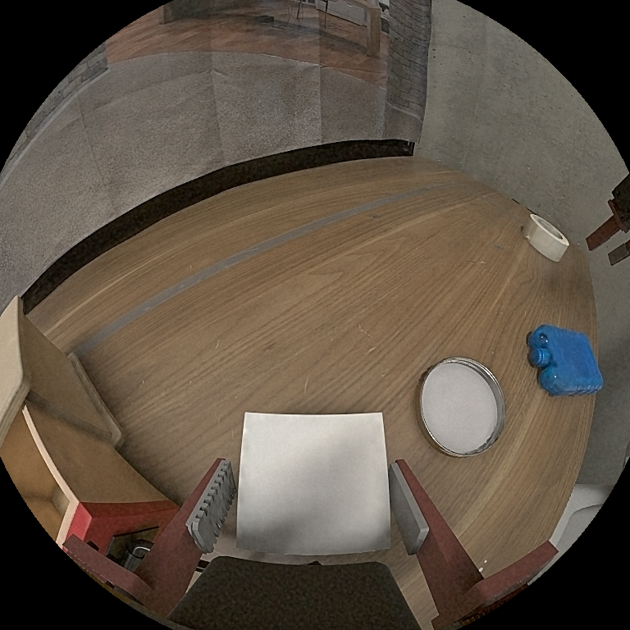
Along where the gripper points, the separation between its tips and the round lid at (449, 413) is 7.0 cm.
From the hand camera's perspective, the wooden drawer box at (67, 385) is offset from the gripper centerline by 1.2 cm up.
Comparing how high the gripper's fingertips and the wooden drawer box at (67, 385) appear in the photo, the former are lower.
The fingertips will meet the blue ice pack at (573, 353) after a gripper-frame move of 30.7 cm right, 2.5 cm up and 7.1 cm forward.
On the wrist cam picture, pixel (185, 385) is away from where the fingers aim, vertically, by 0.9 cm up.
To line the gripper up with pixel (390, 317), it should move 7.6 cm right and 6.4 cm up.
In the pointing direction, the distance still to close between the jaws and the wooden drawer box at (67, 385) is 3.1 cm.
